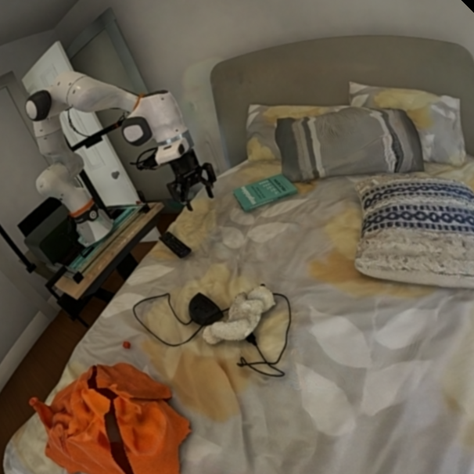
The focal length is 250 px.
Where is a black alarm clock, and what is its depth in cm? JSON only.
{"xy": [198, 307], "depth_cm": 66.4}
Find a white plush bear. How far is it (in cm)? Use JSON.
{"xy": [253, 307], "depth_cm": 56.2}
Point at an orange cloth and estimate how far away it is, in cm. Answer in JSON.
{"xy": [65, 418], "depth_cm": 40.9}
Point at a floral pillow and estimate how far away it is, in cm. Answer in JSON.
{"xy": [431, 121], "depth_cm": 67.9}
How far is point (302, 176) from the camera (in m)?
0.994
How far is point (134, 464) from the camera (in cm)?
33.4
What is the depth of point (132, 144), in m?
0.608
